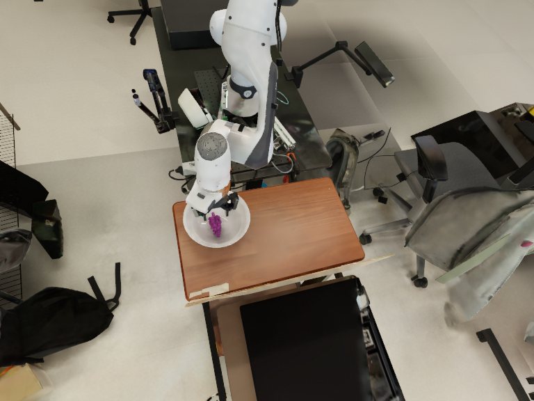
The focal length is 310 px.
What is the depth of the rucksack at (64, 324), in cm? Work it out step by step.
Physical span ≈ 29.2 cm
Endpoints: (47, 287), (74, 345)
Apparent span = sqrt((74 - 47)^2 + (345 - 287)^2) = 64 px
Distance from the camera = focal length * physical span / apparent span = 310 * 29.2 / 64 = 141.4 cm
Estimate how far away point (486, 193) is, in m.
1.163
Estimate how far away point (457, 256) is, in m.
1.460
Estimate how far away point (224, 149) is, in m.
0.707
